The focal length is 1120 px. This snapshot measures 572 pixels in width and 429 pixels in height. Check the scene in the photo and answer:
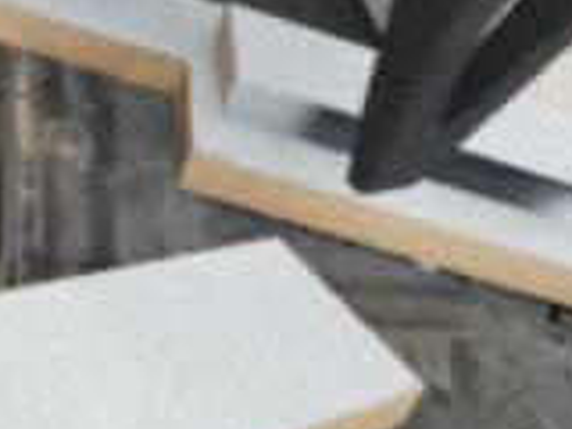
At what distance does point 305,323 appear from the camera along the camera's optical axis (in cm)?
29.7

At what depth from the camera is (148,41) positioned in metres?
0.399

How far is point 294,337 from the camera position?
29.0 centimetres

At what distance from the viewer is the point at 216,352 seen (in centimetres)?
27.2

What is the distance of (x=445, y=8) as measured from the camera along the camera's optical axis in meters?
0.141

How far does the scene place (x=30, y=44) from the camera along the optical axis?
388 mm

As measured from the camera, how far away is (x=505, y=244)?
0.380 meters

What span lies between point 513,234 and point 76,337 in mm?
183

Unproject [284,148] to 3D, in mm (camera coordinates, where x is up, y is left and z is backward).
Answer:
(22, 1, -373)

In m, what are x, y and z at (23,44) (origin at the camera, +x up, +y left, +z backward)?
(0.060, 0.093, -0.387)

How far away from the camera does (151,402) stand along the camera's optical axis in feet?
0.813

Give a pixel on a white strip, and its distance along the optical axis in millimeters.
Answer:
[69, 23], 386 millimeters
